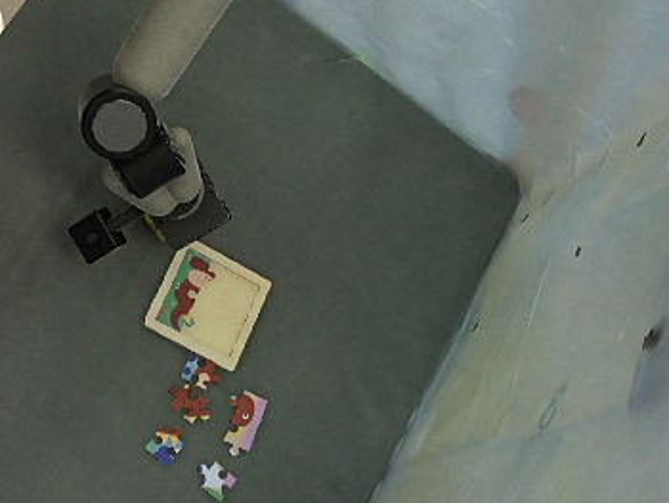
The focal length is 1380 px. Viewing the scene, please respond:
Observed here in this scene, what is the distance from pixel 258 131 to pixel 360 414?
334 millimetres

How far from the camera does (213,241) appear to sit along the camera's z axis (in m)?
1.492

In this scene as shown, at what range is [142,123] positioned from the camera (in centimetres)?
116.8

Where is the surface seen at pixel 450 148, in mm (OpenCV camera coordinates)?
(138, -123, 1650)

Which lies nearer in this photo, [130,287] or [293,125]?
[130,287]

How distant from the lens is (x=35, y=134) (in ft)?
4.717

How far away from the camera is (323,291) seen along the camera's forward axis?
1.533 meters

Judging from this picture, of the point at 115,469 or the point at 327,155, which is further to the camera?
the point at 327,155

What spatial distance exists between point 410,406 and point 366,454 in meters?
0.078

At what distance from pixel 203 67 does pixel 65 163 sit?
19.9 centimetres

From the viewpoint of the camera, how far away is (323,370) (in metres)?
1.510

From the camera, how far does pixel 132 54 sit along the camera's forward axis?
3.800ft

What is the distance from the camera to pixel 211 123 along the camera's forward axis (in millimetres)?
1526

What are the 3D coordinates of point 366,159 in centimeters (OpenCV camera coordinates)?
(3.6, -10.6, 159.7)

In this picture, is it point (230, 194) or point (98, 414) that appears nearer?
point (98, 414)

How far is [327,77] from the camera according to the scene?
1603 millimetres

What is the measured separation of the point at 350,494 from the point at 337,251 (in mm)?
269

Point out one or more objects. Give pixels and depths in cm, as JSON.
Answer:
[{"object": "wooden puzzle board", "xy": [211, 333], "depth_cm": 146.2}]
